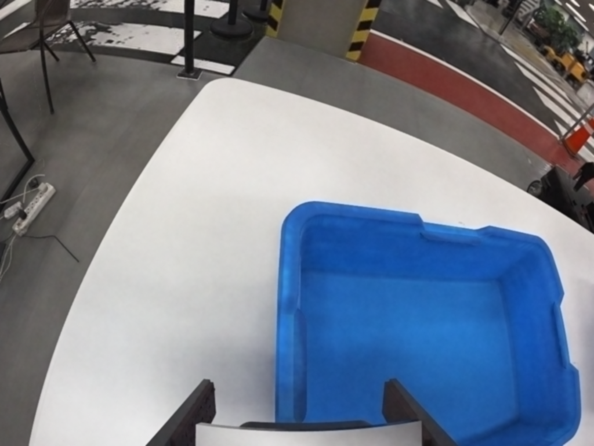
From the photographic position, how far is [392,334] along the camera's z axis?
26.2 centimetres

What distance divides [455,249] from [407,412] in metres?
0.21

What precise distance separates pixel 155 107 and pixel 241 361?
59.83 inches

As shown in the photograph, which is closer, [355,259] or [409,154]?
[355,259]

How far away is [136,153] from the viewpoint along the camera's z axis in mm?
1209

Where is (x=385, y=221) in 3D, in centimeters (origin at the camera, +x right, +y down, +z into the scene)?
(7.0, -0.1, 23.1)

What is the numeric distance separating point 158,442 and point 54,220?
1.30 m

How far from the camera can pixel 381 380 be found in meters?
0.24

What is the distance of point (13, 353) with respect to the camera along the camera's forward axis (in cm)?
66.7

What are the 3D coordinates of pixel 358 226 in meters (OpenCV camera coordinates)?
(0.049, 0.003, 0.234)

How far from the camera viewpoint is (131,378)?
0.20 meters

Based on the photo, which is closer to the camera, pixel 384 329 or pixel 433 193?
pixel 384 329

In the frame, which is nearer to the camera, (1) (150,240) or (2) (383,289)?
(1) (150,240)

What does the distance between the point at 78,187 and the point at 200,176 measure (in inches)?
44.66

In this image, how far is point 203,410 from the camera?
0.361 ft

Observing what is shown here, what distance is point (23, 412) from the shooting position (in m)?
0.58

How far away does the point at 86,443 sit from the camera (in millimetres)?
155
